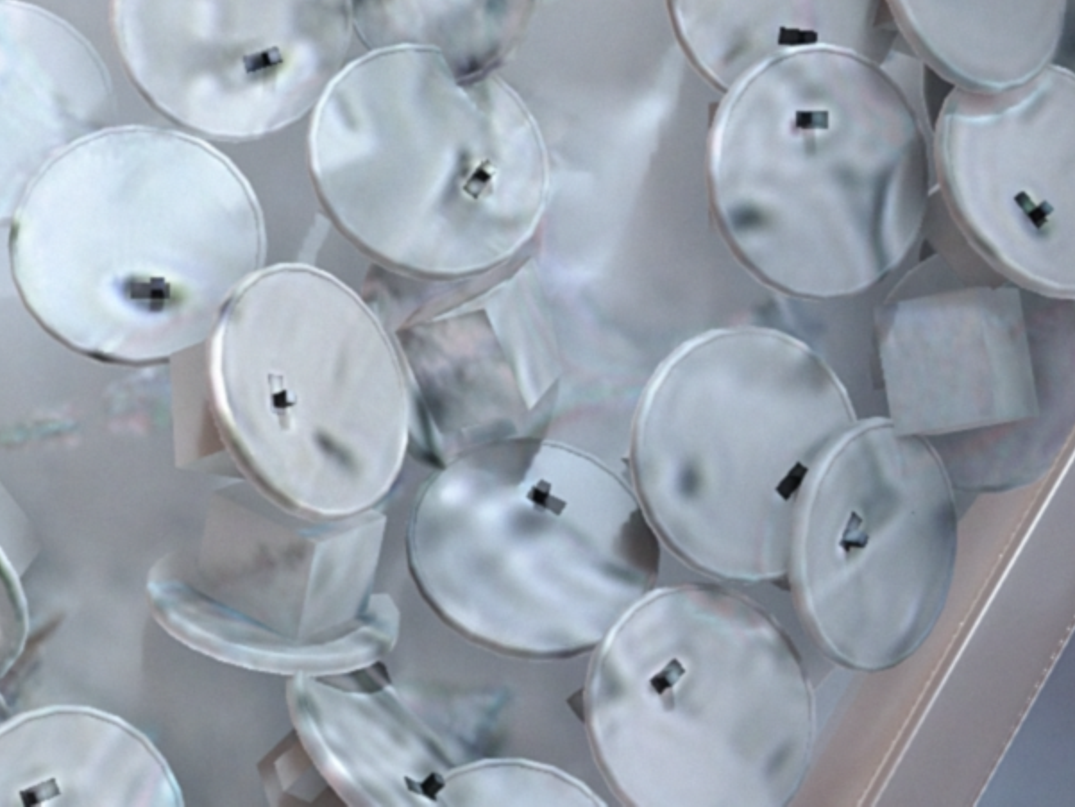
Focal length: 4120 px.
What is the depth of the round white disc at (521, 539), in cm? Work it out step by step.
True size ≈ 3.0 cm
Edge pixels: (448, 468), (608, 624)
Size in the image = √((608 - 448)² + (624 - 468)²) = 223 px
Depth = focal length × true size / size in the image = 4120 × 3.0 / 223 = 55.4 cm
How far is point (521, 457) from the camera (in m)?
0.54
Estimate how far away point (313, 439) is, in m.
0.51
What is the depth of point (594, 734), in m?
0.51
